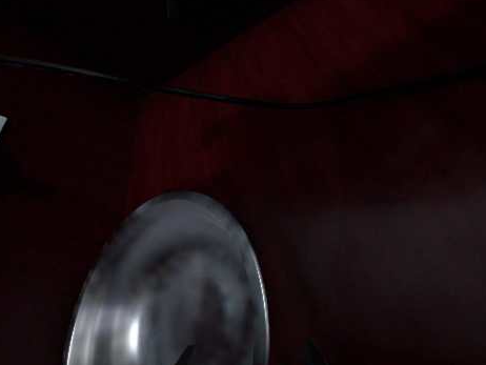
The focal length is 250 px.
end effector to the black charger cable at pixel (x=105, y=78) axial (mm) = 70
forward distance from fingertips along the tool axis to pixel (x=121, y=353) (mm) = 63
Euclidean distance to pixel (x=129, y=343) from fingertips (mm) = 155
